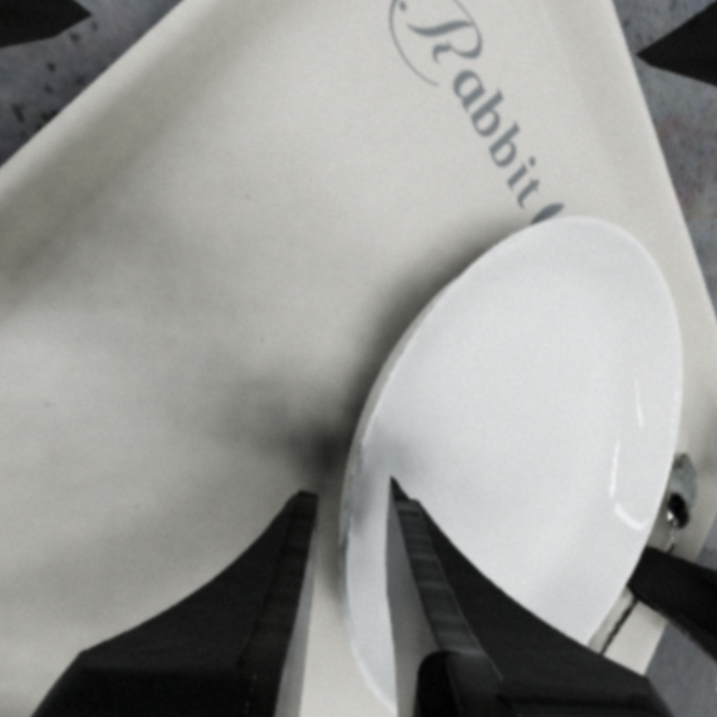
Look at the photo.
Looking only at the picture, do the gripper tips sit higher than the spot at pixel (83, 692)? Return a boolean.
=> true
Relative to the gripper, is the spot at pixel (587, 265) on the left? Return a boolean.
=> false
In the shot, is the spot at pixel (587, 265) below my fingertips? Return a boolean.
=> false
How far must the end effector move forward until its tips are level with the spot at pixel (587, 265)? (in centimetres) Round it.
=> 7cm
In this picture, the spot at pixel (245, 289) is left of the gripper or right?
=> left
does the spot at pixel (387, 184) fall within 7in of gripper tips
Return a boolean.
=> true
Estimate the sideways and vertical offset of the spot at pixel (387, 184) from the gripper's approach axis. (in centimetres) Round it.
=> 1cm right; 9cm up
